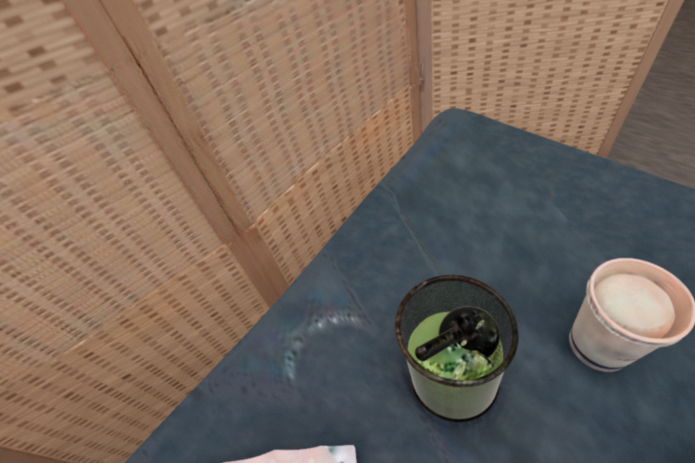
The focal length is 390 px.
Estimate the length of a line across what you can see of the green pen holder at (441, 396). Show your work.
Real span ≈ 13.0 cm
Opposite edges: (439, 276), (483, 415)
Span in pixels = √((483 − 439)² + (415 − 276)²) = 146 px
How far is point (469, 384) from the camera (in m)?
0.27
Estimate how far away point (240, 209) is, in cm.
59.8
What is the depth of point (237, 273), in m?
0.68
